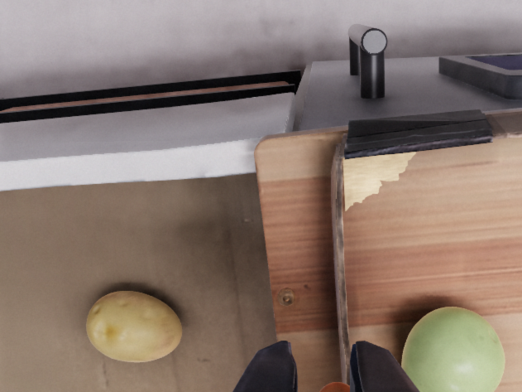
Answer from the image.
Work out how far the gripper fingertips are from the yellow toy potato at (141, 316). Use cm. 16.0 centimeters in a straight line.
What planar move lines the claw up with the shallow open box at (405, 137), no forward motion in cm? The offset is 2.8 centimeters to the right and 6.4 centimeters up.
How far forward until the jaws are level with the shallow open box at (405, 137) in cm? Roughly 4.5 centimeters.
